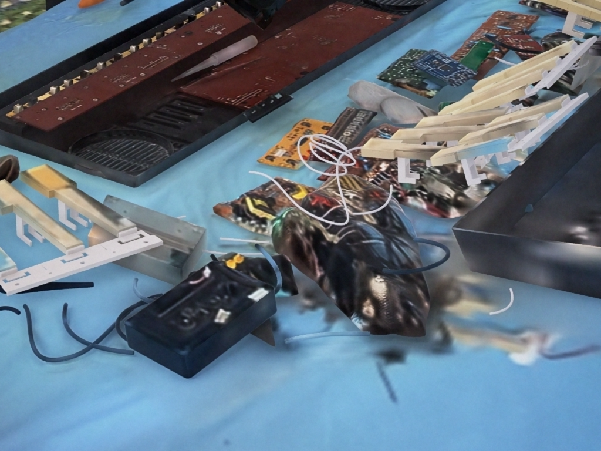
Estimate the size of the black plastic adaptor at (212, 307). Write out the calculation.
Real size ≈ 11.8 cm
Edge pixels: (147, 357), (253, 277)
Size in the image = √((253 - 147)² + (357 - 277)²) = 133 px
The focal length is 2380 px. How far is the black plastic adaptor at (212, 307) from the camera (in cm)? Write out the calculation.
Distance = focal length × real size / size in the image = 2380 × 11.8 / 133 = 211.2 cm
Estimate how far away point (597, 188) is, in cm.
227.9
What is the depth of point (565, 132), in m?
2.317
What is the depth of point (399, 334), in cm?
201.3
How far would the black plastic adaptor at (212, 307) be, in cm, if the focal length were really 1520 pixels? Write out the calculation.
Distance = focal length × real size / size in the image = 1520 × 11.8 / 133 = 134.9 cm
